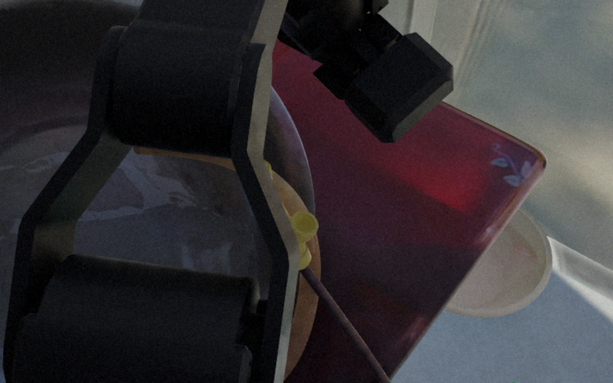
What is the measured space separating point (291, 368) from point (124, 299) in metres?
0.386

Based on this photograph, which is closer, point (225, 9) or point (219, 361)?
point (219, 361)

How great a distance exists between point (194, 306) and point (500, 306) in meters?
1.619

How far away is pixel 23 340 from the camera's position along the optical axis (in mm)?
248

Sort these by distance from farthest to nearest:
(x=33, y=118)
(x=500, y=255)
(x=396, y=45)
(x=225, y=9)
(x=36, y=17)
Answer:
(x=500, y=255) → (x=33, y=118) → (x=36, y=17) → (x=396, y=45) → (x=225, y=9)

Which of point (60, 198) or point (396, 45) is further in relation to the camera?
point (396, 45)

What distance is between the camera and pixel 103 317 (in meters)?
0.250

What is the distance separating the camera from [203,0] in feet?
0.908

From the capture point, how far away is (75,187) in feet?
0.875

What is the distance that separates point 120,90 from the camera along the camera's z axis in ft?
0.835

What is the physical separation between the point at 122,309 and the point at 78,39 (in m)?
0.503

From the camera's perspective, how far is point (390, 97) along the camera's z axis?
1.698ft

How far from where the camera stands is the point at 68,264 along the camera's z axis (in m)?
0.265

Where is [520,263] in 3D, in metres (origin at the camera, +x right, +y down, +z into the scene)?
(0.463, 0.157, 1.867)

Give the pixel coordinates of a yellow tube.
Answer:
(306, 224)

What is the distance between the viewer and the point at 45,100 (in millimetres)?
741

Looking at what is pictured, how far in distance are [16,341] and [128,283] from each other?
36 millimetres

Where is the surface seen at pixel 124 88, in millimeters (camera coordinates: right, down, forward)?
(-54, -30, 254)
